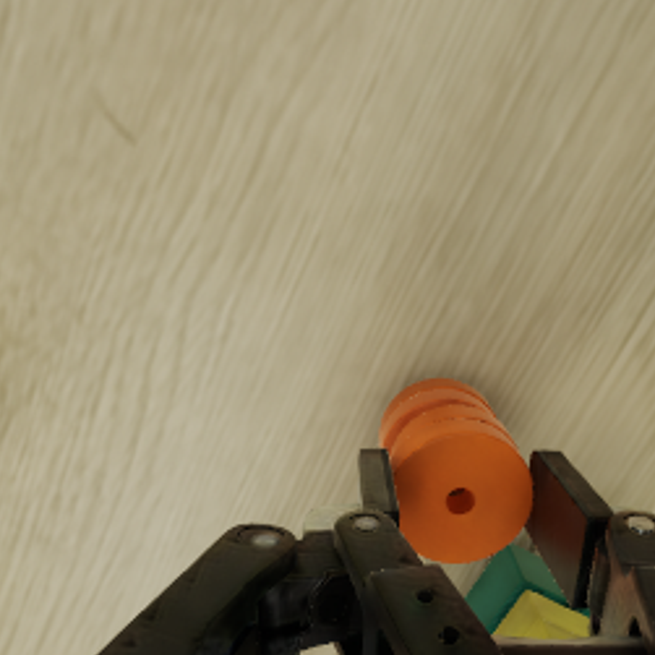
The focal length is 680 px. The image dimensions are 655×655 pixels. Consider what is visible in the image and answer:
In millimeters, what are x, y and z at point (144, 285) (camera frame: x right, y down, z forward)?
(-53, -11, 201)

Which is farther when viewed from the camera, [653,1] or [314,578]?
[653,1]

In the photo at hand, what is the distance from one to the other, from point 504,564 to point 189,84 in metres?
0.17

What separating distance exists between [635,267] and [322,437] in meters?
0.10

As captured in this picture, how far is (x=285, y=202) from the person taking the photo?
196mm

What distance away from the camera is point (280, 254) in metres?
0.20

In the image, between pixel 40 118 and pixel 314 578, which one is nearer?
pixel 314 578

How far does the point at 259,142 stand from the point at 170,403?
0.08m

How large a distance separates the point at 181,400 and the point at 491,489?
10.0cm

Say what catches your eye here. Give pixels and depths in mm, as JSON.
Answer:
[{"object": "orange disc", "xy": [442, 520], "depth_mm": 160}]

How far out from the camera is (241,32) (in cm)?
18.7

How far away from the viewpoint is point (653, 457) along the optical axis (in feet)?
0.69

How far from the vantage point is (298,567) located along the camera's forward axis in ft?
0.38

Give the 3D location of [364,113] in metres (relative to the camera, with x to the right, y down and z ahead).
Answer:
(0.010, -0.055, 0.190)

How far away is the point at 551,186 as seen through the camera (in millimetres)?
193

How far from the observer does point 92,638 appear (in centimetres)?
22.9

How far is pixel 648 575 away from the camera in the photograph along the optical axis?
9.7cm
